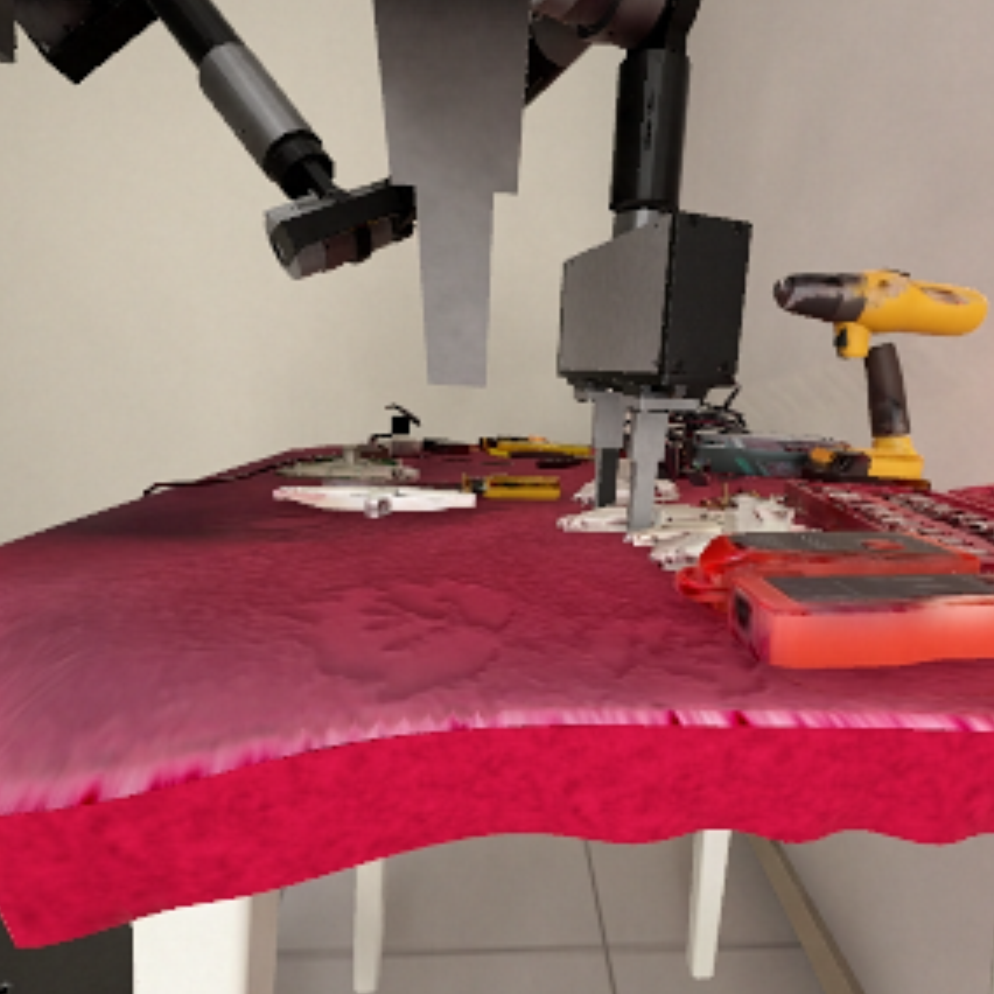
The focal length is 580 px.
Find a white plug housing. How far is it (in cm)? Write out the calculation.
Location: (390, 498)
Opposite edges: (301, 502), (476, 502)
Span in the image = 476 - 301 = 175 px
Actual span ≈ 11.1 cm
Distance = focal length · actual span / span in the image = 580 · 11.1 / 175 = 36.8 cm
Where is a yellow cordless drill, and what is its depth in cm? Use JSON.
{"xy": [876, 306], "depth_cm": 51.0}
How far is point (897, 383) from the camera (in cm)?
53.3
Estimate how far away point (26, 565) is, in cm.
25.6
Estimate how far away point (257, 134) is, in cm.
56.3
